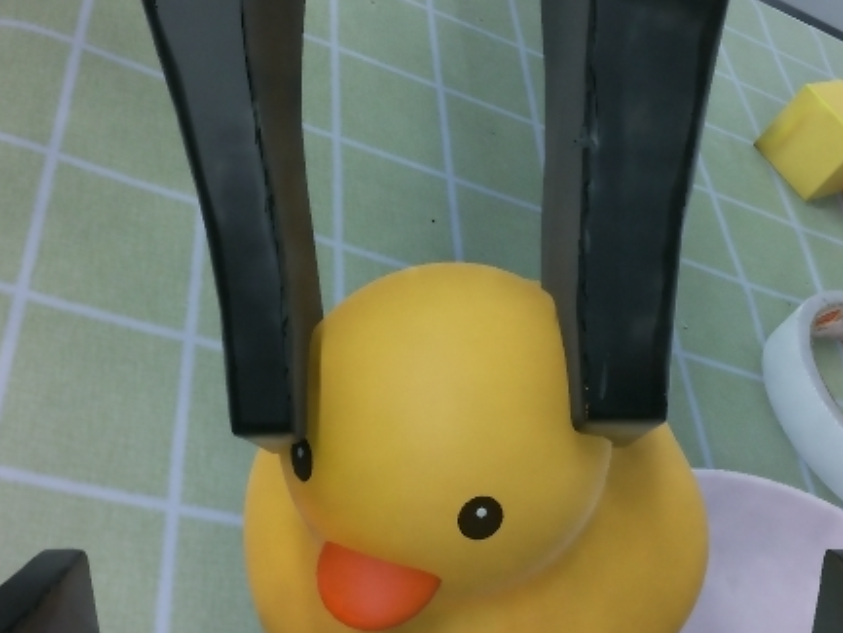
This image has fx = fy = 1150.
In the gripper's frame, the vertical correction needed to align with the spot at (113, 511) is 5.5 centimetres down.
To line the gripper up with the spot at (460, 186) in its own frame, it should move 0.4 centimetres to the right and 3.2 centimetres down.
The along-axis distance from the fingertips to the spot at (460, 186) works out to 26.0 centimetres.
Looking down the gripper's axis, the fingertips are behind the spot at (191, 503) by 11.5 centimetres.
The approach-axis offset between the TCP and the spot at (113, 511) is 10.6 centimetres.
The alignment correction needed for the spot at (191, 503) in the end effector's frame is 5.5 centimetres to the left and 5.9 centimetres down.
